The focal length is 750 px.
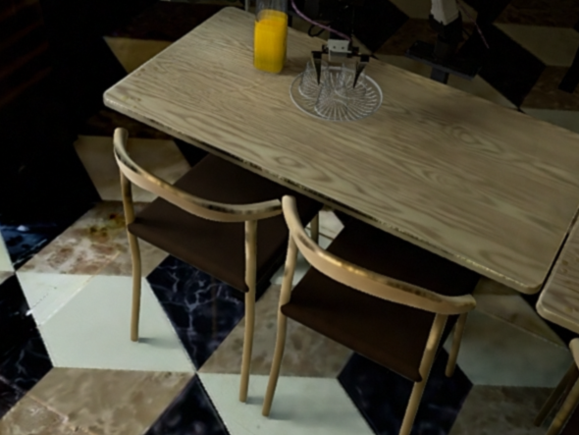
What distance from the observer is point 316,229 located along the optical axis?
2168 millimetres

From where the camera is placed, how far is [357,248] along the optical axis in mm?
1989

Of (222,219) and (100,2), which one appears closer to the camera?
(222,219)

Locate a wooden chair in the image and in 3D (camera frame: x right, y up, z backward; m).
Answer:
(373,290), at (0.174, -0.151, -1.547)

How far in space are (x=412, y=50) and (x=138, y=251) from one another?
965 mm

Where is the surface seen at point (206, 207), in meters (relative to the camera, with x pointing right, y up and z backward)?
(-0.185, 0.021, -1.694)

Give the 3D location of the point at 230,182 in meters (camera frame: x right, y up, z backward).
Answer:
(-0.168, 0.100, -2.147)

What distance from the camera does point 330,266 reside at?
157.1cm

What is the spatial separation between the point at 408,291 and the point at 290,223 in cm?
31.0

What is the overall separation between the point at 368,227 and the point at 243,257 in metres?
0.358

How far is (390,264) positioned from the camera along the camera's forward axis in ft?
6.422

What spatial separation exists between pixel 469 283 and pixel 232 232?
0.637 m

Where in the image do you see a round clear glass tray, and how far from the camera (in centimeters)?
(354, 109), 197.5 centimeters

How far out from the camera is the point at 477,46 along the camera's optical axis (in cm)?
362.5

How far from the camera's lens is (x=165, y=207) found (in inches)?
80.78

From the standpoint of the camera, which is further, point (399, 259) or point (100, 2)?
point (100, 2)

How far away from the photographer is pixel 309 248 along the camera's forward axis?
1595 mm

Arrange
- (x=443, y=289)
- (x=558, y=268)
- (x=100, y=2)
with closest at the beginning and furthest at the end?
(x=558, y=268) → (x=443, y=289) → (x=100, y=2)

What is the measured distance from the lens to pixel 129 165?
69.59 inches
